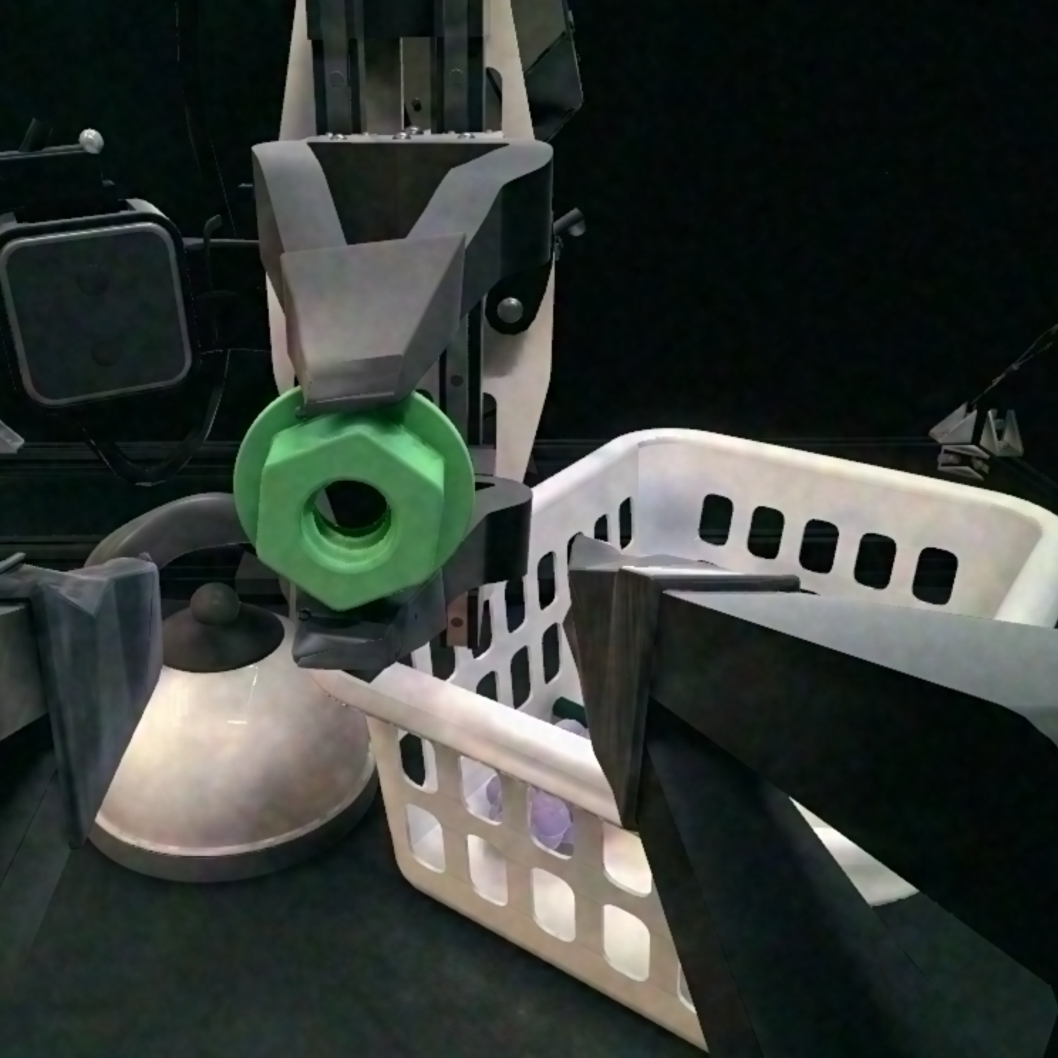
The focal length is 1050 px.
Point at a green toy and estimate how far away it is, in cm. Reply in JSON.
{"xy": [420, 543], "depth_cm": 14.0}
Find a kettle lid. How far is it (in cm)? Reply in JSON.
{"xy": [223, 623], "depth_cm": 40.8}
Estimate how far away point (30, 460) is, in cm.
77.5
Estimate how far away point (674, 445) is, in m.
0.512
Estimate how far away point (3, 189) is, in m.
0.254
